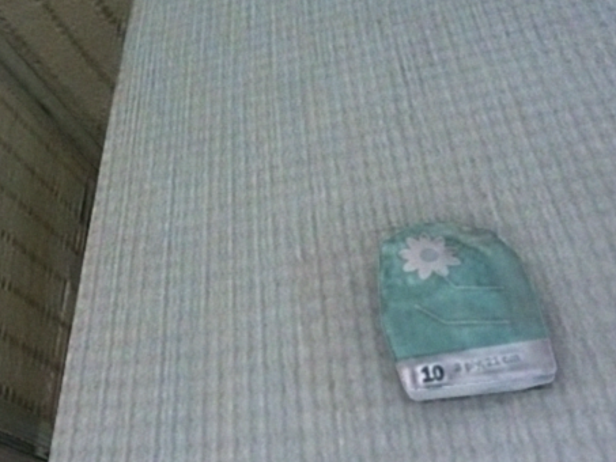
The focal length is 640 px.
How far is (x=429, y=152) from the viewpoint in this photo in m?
0.36

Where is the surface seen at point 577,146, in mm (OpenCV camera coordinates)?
(137, -44, 339)

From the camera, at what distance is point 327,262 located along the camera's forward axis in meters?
0.34

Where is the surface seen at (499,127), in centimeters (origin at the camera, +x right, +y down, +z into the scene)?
(10.4, -5.7, 35.8)

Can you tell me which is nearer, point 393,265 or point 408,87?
point 393,265

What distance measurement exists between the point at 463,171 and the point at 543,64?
8.6cm

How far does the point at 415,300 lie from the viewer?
0.951 ft

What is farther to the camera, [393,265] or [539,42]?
[539,42]

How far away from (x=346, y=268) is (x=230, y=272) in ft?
0.21

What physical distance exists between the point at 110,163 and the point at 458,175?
0.746 ft

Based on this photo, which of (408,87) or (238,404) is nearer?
(238,404)

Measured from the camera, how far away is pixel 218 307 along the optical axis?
0.34 meters

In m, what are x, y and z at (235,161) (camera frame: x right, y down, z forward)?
(-0.045, -0.044, 0.395)

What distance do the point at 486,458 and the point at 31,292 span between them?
1.964ft

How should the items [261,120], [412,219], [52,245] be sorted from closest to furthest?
[412,219] < [261,120] < [52,245]

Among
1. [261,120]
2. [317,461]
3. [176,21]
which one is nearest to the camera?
[317,461]

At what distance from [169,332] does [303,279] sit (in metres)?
0.08

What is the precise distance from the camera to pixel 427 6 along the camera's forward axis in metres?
0.43

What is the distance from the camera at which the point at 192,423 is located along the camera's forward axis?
0.31 metres

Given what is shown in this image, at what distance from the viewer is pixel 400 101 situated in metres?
0.39

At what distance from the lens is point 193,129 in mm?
419

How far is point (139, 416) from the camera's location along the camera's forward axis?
31.6cm

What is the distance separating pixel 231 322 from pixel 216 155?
0.12 metres
